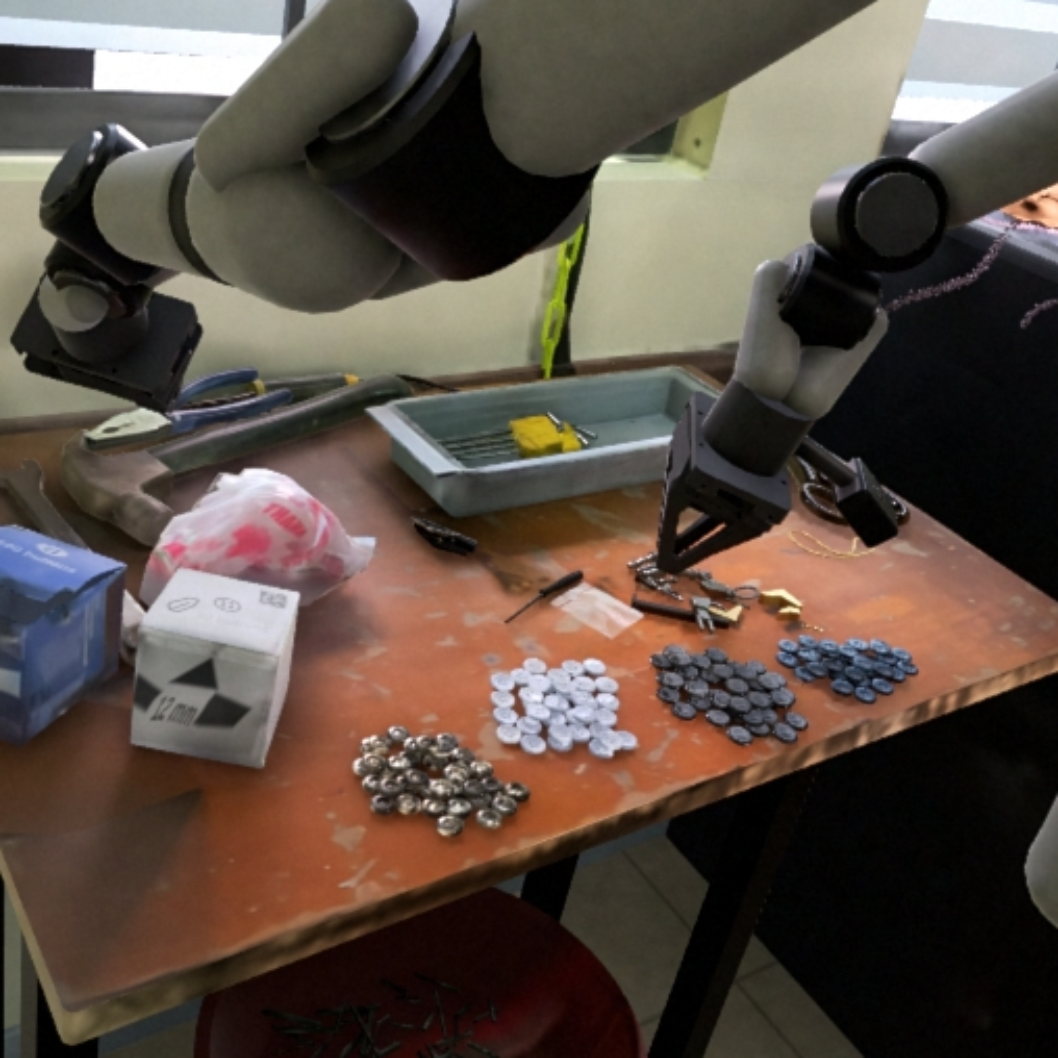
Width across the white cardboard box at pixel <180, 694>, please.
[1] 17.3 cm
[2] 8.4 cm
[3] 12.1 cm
2
